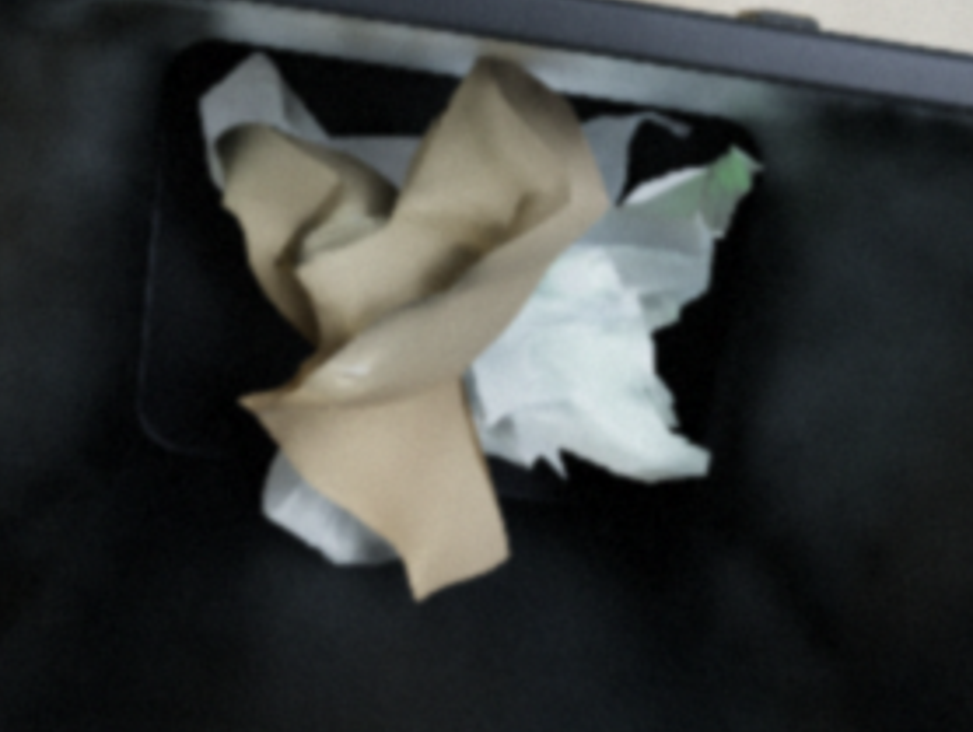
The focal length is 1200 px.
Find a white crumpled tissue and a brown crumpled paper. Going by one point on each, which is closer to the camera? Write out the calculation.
White crumpled tissue: at (582, 366), depth ≈ 27.0 cm
Brown crumpled paper: at (414, 323), depth ≈ 23.1 cm
Comparison: 23.1 < 27.0
Answer: brown crumpled paper
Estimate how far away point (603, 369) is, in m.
0.270
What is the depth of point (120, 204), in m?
0.290
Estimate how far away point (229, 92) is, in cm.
29.3
